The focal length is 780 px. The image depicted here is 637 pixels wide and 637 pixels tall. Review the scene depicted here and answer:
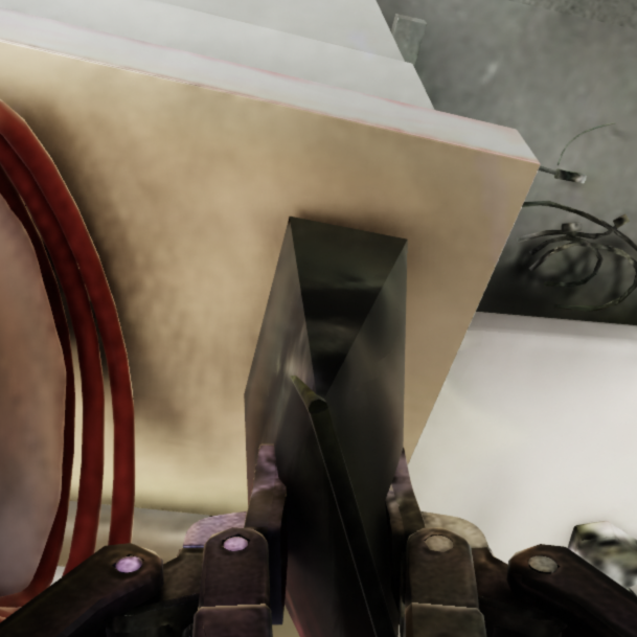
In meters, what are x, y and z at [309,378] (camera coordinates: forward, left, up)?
(0.148, 0.002, -0.011)

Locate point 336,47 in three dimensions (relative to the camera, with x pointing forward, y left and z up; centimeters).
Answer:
(35.7, -0.8, 12.5)

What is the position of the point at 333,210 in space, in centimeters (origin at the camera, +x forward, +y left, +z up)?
(23.8, -0.4, 3.3)

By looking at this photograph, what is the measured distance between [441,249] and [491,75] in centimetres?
95.6

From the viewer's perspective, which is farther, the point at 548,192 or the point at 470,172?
the point at 548,192

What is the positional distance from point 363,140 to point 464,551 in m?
0.128

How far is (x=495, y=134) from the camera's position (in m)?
0.244

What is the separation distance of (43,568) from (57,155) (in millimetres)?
115

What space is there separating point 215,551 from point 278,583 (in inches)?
0.79

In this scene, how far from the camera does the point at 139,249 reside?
0.243 m

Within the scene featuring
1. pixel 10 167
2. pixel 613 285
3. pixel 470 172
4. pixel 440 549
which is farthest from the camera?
pixel 613 285

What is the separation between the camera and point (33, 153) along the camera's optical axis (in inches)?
8.06

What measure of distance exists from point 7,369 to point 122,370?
0.056m

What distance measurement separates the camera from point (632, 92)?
1144 mm

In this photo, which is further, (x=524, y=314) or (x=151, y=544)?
(x=524, y=314)

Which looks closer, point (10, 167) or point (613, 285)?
point (10, 167)

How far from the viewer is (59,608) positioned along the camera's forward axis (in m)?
0.124

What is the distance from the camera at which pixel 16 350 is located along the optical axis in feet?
0.660

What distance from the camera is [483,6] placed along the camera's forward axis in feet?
3.491

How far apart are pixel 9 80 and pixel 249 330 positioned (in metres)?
0.105

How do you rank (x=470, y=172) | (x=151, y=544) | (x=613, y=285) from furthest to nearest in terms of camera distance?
(x=613, y=285), (x=151, y=544), (x=470, y=172)

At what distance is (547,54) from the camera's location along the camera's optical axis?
1106 mm

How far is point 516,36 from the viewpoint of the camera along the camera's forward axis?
3.573 ft
